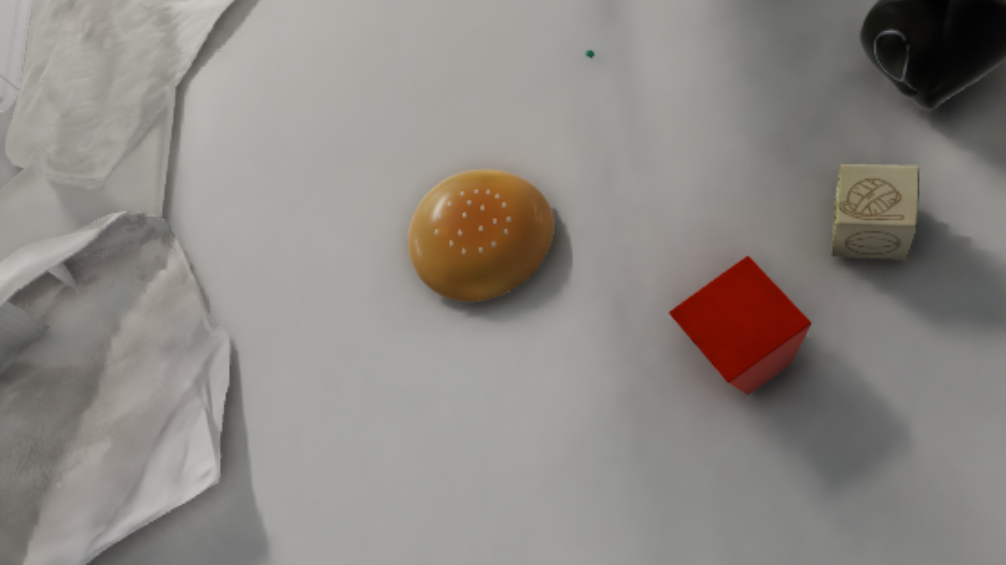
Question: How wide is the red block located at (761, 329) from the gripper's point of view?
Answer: 0.041 m

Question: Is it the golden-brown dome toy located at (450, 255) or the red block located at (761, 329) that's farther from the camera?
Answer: The golden-brown dome toy

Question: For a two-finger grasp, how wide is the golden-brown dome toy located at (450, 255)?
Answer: 0.071 m

